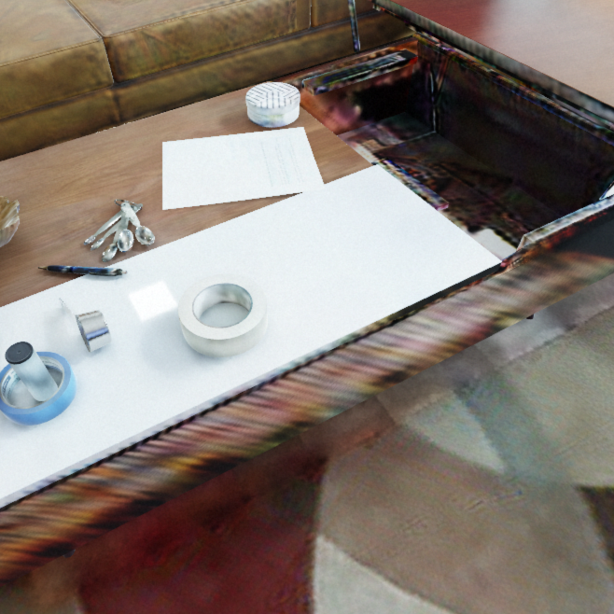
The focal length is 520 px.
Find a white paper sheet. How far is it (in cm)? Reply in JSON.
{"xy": [271, 161], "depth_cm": 94.5}
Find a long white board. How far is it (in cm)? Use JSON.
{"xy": [349, 269], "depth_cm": 75.5}
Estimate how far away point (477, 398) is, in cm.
107.3
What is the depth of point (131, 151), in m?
0.99
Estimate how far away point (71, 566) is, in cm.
90.1
